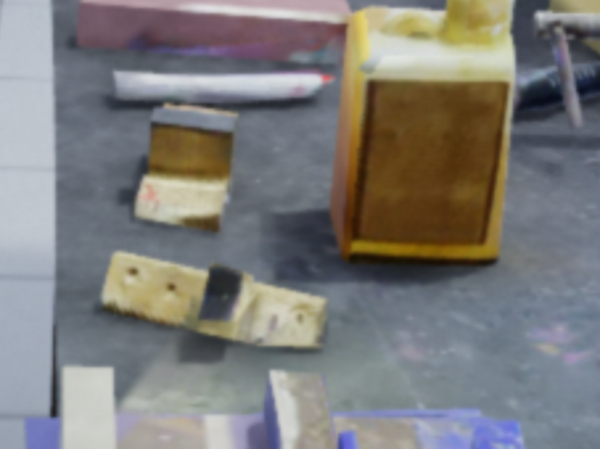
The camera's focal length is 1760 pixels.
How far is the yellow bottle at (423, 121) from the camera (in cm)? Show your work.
Real size ~ 13.0 cm
Edge pixels: (411, 263), (433, 10)
Size in pixels = sqrt((433 - 411)**2 + (263 - 10)**2) = 254 px
Depth = focal length * real size / size in pixels = 1760 * 13.0 / 254 = 90.1 cm
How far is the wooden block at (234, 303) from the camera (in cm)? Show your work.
Real size ~ 10.5 cm
Edge pixels: (106, 276), (327, 324)
Size in pixels = sqrt((327 - 106)**2 + (324 - 276)**2) = 226 px
Depth = focal length * real size / size in pixels = 1760 * 10.5 / 226 = 81.8 cm
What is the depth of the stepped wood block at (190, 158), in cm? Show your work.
Real size ~ 6.2 cm
Edge pixels: (179, 223), (200, 106)
Size in pixels = sqrt((200 - 179)**2 + (223 - 106)**2) = 119 px
Depth = focal length * real size / size in pixels = 1760 * 6.2 / 119 = 91.7 cm
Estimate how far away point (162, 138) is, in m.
0.902
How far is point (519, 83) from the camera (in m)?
1.040
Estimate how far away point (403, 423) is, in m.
0.725
